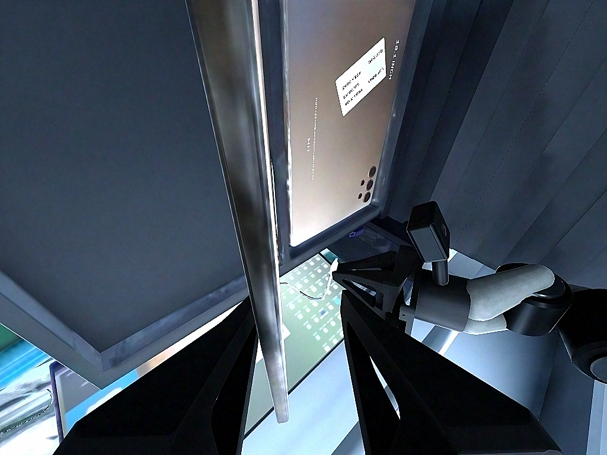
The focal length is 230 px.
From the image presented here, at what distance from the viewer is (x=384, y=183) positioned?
375mm

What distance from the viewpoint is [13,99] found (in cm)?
11.5

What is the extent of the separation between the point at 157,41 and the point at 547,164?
0.37 m

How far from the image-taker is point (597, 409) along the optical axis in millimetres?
909

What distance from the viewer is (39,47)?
0.370 ft

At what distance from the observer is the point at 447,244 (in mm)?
207

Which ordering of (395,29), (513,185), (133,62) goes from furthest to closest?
(513,185) → (395,29) → (133,62)

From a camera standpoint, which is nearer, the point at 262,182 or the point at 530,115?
the point at 262,182

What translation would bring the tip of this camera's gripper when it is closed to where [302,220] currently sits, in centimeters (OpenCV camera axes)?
(-0.1, -4.5, 18.3)

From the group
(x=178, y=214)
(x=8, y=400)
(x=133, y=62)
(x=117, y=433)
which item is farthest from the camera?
(x=8, y=400)

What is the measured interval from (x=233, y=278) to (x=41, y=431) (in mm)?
775

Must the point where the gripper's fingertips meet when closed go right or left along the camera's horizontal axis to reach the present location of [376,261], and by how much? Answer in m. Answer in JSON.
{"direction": "right", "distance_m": 0.088}

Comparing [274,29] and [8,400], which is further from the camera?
[8,400]

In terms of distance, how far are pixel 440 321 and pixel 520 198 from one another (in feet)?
0.61

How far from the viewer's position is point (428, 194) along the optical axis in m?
0.37

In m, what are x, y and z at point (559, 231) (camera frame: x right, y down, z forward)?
(0.297, 0.004, 0.271)

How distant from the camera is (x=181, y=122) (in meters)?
0.17

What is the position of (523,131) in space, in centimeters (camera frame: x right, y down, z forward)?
(24.5, -10.7, 26.0)

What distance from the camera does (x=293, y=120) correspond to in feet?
0.71

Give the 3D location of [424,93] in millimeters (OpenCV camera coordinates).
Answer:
(166, -184, 321)

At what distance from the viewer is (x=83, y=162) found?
14.3cm

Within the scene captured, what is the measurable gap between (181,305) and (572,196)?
437mm

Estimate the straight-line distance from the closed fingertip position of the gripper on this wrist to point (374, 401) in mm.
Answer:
50

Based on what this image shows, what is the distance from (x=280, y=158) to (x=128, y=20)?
0.410 feet

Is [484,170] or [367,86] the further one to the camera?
[484,170]

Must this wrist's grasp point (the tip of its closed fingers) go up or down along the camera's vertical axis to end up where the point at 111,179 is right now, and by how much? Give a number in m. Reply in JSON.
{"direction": "up", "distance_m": 0.068}

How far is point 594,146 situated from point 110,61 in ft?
1.33
